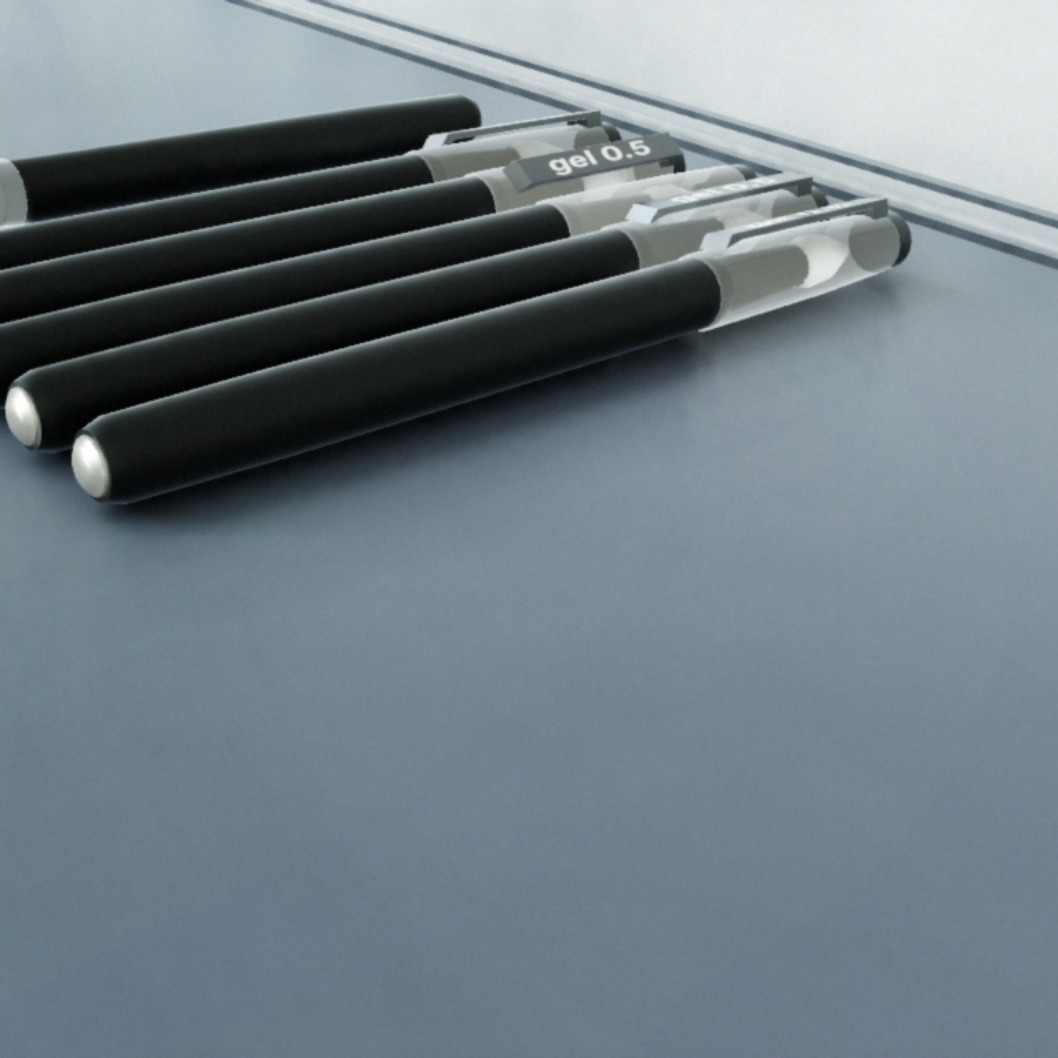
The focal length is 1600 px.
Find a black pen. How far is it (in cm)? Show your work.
Position in the image: (584, 335)
Edges: (385, 337), (408, 419)
Span in the image = √((408 - 385)² + (419 - 337)²) = 85 px
Actual span ≈ 1.1 cm
Distance = focal length × actual span / span in the image = 1600 × 1.1 / 85 = 20.7 cm
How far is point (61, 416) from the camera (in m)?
0.18
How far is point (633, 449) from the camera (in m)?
0.20
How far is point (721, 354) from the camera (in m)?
0.23
